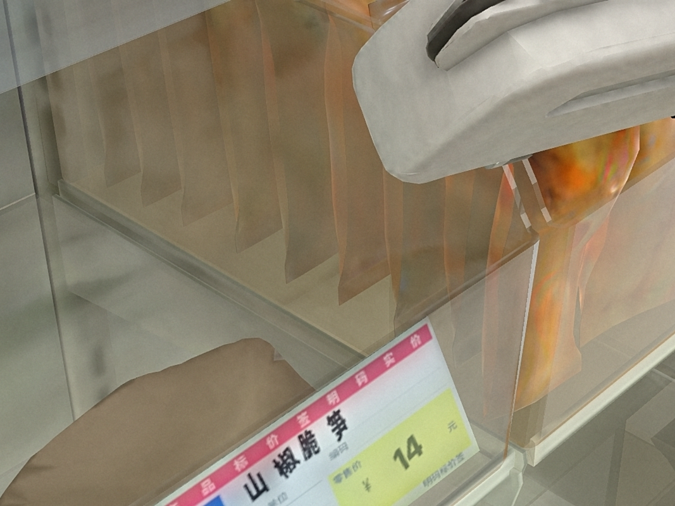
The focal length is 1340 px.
- farther from viewpoint pixel (x=266, y=380) vs pixel (x=271, y=428): Pixel (x=266, y=380)
- measured distance pixel (x=148, y=474) to pixel (x=383, y=74): 19.3 cm
- pixel (x=383, y=74) camera distance: 32.5 cm
- pixel (x=271, y=428) ↔ pixel (x=555, y=37) distance: 12.9 cm
- pixel (x=613, y=183) / pixel (x=266, y=380) distance: 13.9 cm
- pixel (x=555, y=37) or pixel (x=613, y=183) farther away: Pixel (x=613, y=183)
- pixel (x=442, y=451)/pixel (x=148, y=474) closer to camera: Pixel (x=442, y=451)
